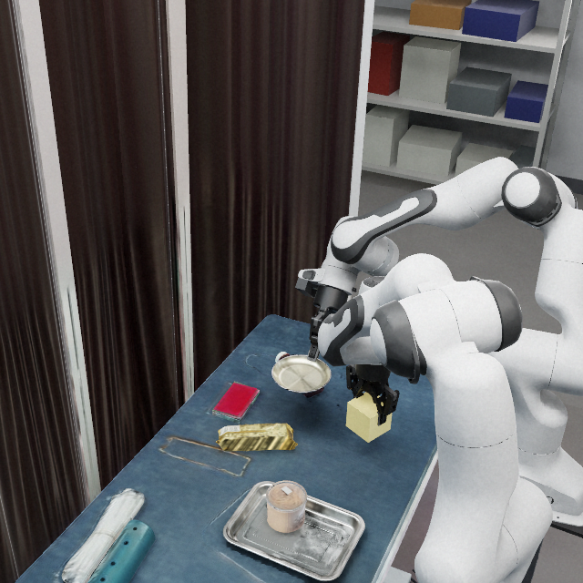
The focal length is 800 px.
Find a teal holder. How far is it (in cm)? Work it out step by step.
Pixel: (115, 560)
Opposite edges: (110, 548), (138, 567)
Apparent size = sqrt((138 - 110)**2 + (567 - 548)**2) = 34 px
Actual size ~ 6.4 cm
Depth = focal length * actual size / apparent size = 800 * 6.4 / 34 = 150.6 cm
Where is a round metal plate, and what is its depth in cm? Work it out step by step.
Pixel: (302, 377)
Opposite edges: (272, 369), (330, 378)
Apparent size = sqrt((330 - 272)**2 + (378 - 369)**2) = 59 px
Actual size ~ 13.4 cm
Depth = focal length * actual size / apparent size = 800 * 13.4 / 59 = 181.7 cm
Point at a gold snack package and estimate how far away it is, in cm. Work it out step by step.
Pixel: (235, 439)
Opposite edges: (218, 438), (293, 436)
Apparent size = sqrt((293 - 218)**2 + (438 - 436)**2) = 75 px
Actual size ~ 16.9 cm
Depth = focal length * actual size / apparent size = 800 * 16.9 / 75 = 180.3 cm
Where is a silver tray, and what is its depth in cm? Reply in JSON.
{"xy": [330, 537], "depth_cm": 161.0}
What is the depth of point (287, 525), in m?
1.600
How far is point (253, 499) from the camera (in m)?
1.676
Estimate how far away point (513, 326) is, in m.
1.122
